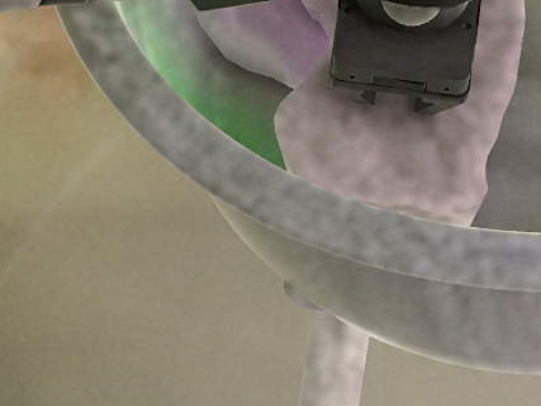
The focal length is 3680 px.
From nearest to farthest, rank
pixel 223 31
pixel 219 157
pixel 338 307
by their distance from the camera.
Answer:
pixel 219 157
pixel 338 307
pixel 223 31

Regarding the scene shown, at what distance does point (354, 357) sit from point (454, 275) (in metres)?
0.309

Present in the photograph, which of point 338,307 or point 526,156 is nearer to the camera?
point 338,307

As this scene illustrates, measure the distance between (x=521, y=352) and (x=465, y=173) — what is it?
4.76 inches

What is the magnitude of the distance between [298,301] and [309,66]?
0.405 ft

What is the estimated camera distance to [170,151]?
1631mm

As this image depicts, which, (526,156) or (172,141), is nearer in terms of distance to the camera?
(172,141)

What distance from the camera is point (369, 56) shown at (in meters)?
1.736

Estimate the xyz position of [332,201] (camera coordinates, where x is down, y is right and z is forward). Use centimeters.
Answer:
(-0.1, 2.7, 160.1)

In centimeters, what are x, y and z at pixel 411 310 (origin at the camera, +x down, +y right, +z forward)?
(4.9, 6.4, 168.5)

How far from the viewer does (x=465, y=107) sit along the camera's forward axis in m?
1.815

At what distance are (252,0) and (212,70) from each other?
0.118 metres

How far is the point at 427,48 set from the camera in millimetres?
1740

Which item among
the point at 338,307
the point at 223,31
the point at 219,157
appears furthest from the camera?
the point at 223,31

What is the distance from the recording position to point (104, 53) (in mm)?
1658

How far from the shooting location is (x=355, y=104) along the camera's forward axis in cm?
179.9

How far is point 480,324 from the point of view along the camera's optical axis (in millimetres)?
1679

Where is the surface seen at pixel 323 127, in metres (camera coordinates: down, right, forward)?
(-0.037, 0.026, 1.794)

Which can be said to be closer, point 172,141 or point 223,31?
point 172,141

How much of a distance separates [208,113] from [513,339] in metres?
0.235

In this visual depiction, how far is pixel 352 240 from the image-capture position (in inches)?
62.69

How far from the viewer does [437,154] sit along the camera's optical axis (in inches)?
70.51

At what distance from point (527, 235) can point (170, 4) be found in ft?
1.033
